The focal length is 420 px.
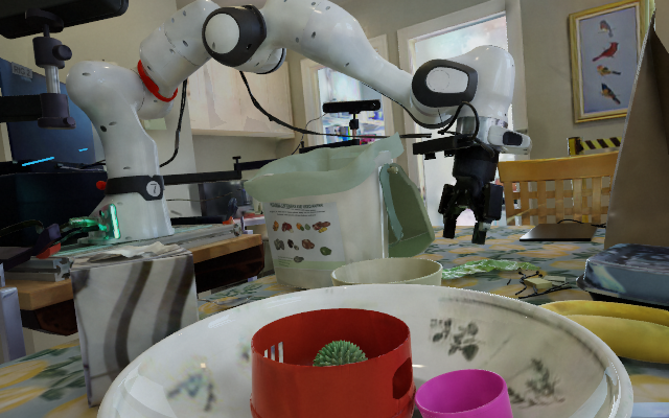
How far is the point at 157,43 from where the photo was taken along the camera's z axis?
33.71 inches

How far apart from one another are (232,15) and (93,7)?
34.5cm

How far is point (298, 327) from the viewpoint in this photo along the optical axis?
0.365m

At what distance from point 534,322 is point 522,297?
0.265 meters

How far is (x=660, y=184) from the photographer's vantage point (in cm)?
58.8

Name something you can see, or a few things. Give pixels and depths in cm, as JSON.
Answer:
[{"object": "chair", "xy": [540, 168], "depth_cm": 159.5}, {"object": "dark tablet", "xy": [575, 234], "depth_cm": 99.2}, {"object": "container", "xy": [326, 162], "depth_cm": 86.3}, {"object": "crinkled green sheet", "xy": [485, 265], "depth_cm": 75.0}]

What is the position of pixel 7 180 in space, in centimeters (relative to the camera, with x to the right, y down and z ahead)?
(-72.2, -6.4, 93.5)

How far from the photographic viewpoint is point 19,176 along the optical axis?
3.058ft

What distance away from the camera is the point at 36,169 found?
1.011m

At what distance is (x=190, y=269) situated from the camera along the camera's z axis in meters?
0.435

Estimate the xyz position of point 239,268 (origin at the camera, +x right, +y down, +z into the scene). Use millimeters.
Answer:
(-254, 159, 1137)

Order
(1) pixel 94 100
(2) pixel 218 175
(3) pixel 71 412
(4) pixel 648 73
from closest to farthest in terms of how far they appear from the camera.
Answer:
(3) pixel 71 412, (4) pixel 648 73, (1) pixel 94 100, (2) pixel 218 175

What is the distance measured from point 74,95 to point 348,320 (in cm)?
78.9

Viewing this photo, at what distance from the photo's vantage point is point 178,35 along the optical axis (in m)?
0.842

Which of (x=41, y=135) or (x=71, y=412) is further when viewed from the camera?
(x=41, y=135)

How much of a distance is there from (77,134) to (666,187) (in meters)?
1.397

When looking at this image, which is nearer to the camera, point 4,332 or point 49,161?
point 4,332

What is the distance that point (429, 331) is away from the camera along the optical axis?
414 mm
